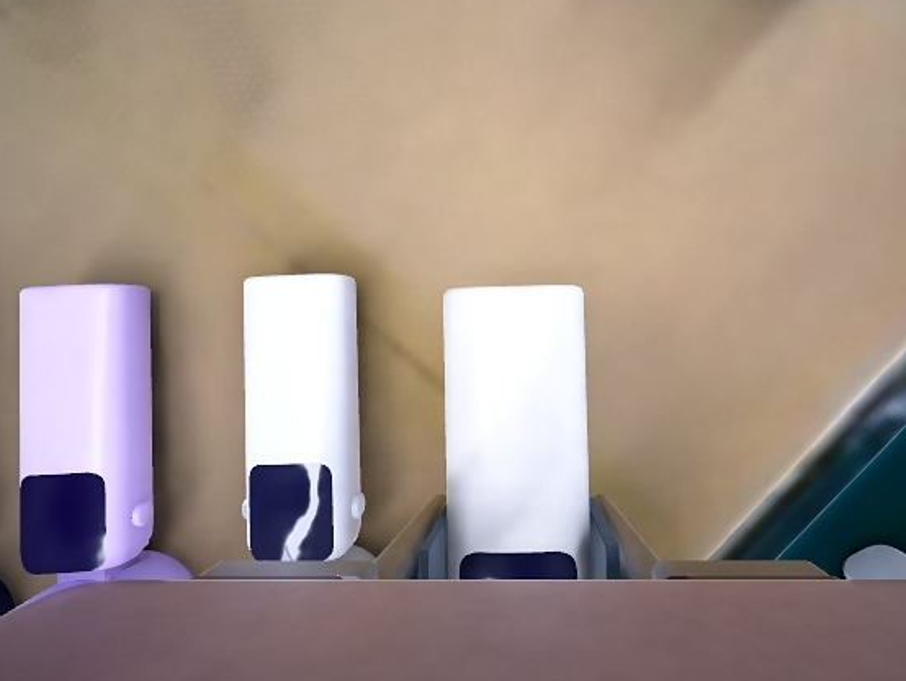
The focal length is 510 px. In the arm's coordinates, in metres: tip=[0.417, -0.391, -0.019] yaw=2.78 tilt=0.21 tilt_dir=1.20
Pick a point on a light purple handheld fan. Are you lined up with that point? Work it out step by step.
Light purple handheld fan: pixel (66, 352)
Spot straight below the gripper: (522, 454)
Error right in the image ≈ -0.163 m
Error up in the image ≈ 0.049 m
Image right, in the arm's axes = (cos(yaw), sin(yaw)) = (cos(2.78), sin(2.78)) = (-0.935, 0.354)
Image up, in the arm's axes = (-sin(yaw), cos(yaw)) = (-0.354, -0.935)
Move = error right · image right + error up · image up = -0.163 · (-0.935, 0.354) + 0.049 · (-0.354, -0.935) = (0.135, -0.104) m
Target = tip + move = (0.417, -0.391) + (0.135, -0.104) = (0.552, -0.495) m
Length of the move = √(0.135² + (-0.104)²) = 0.170 m
Lined up (within 0.02 m)? 0.170 ≥ 0.02, so no
